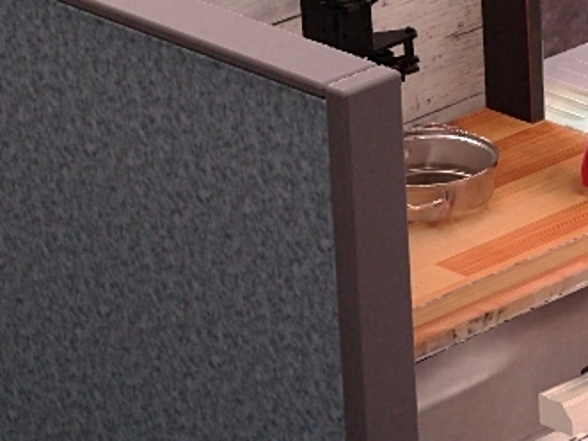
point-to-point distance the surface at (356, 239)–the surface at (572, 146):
0.6 m
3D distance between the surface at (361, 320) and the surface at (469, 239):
0.4 m
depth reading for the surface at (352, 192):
2.3 m
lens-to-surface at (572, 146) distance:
2.8 m
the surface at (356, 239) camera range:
2.3 m
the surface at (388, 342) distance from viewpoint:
2.3 m
